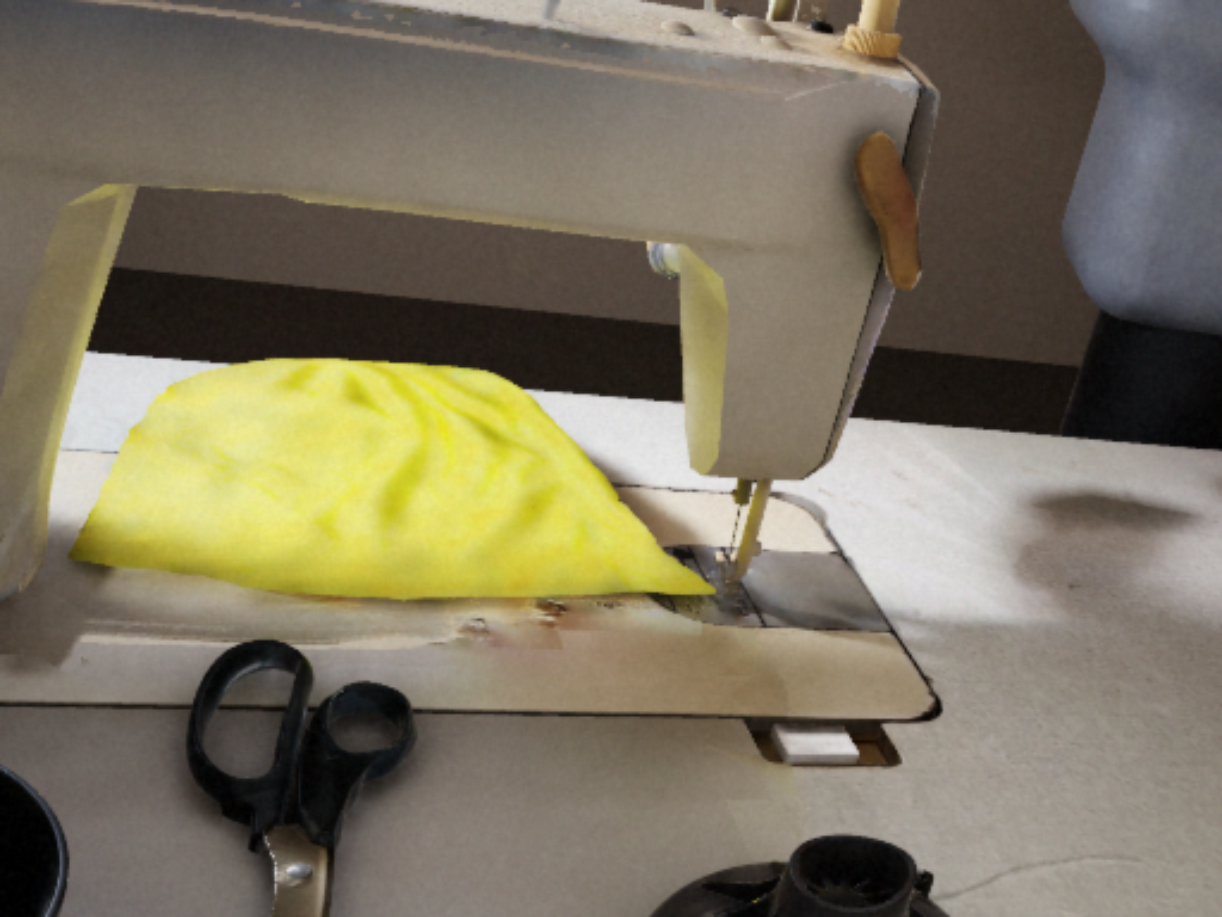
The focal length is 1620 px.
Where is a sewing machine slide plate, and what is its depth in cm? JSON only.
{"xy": [817, 602], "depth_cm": 68.5}
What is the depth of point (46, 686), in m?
0.524
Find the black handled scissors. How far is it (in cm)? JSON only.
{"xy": [299, 853], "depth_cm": 46.6}
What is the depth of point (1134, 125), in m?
1.017
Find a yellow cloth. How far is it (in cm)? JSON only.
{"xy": [263, 505], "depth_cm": 65.5}
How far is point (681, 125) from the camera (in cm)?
53.1
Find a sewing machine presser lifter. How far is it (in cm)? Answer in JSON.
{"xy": [869, 175], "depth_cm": 55.5}
